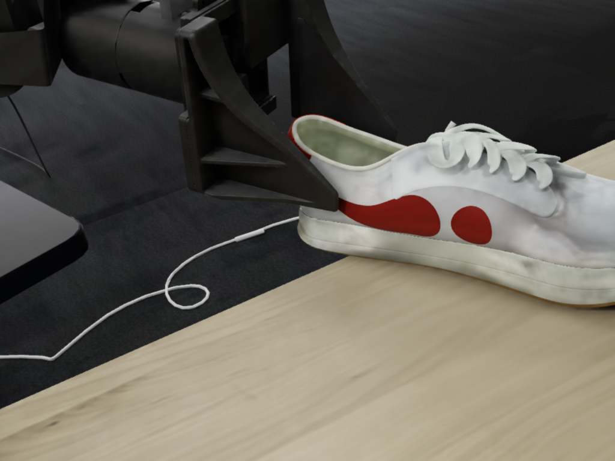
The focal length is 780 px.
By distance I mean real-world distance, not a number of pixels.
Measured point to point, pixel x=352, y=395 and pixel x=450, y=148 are 5.2 inches apart.
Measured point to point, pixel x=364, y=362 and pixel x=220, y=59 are 6.7 inches apart.
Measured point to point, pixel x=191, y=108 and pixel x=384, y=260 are 5.4 inches apart.
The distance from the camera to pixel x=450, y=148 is 15.4 inches.
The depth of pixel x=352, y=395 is 14.0 inches.
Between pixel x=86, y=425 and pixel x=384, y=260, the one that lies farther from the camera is pixel x=384, y=260.
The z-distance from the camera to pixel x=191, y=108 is 16.2 inches.
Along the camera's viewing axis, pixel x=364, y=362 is 14.7 inches out.
